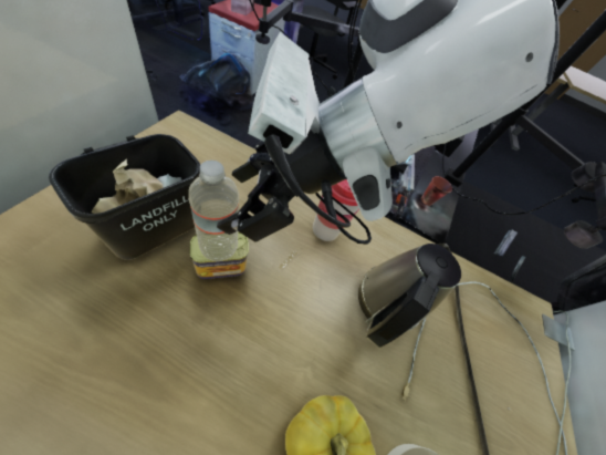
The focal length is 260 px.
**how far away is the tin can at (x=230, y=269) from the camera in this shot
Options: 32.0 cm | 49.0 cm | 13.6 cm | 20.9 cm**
49.0 cm

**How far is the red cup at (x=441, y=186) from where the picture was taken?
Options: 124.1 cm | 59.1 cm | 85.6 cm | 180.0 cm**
85.6 cm

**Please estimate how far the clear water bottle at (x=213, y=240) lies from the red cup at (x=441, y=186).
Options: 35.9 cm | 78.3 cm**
78.3 cm

